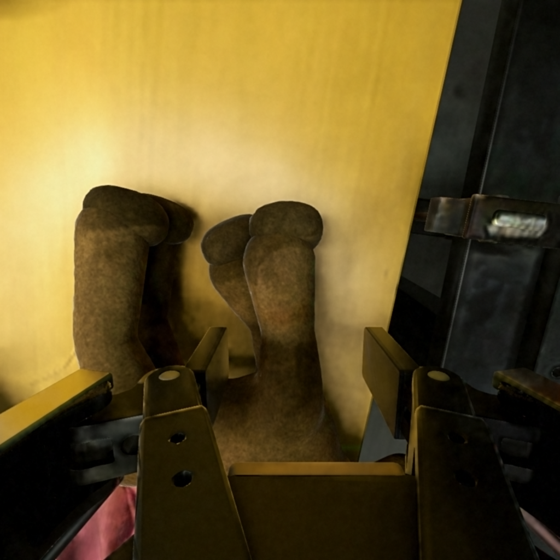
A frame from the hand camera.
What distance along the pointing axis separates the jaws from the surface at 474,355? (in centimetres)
3.8 cm
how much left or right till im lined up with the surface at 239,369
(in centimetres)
2.9 cm to the left
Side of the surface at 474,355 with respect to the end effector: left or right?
Right
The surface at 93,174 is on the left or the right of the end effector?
Left
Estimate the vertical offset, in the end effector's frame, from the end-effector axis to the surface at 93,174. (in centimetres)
7.5 cm up
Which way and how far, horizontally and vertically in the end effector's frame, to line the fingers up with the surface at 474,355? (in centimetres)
10.0 cm to the right, 2.1 cm down
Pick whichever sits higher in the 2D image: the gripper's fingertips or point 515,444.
The gripper's fingertips
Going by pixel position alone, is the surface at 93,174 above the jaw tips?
Yes
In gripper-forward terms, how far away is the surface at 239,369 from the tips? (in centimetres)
4.5 cm
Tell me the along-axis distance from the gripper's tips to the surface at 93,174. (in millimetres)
46 mm
